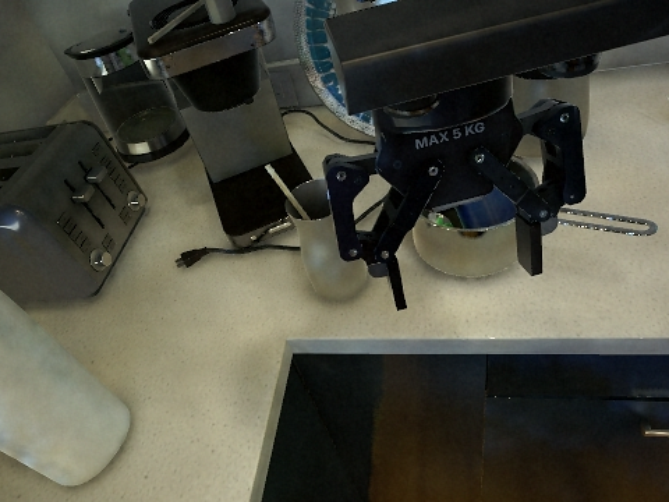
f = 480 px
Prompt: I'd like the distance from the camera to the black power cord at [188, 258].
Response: 78.9 centimetres

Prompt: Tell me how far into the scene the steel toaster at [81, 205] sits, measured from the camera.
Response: 76.1 centimetres

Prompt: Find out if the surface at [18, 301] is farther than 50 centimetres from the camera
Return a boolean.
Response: True

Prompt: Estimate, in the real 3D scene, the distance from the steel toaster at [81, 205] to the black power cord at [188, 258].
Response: 18.5 centimetres

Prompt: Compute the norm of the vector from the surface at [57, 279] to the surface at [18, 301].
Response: 14.5 centimetres

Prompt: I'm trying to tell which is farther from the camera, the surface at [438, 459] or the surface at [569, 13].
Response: The surface at [438, 459]

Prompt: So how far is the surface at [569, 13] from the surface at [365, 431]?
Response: 84.0 centimetres

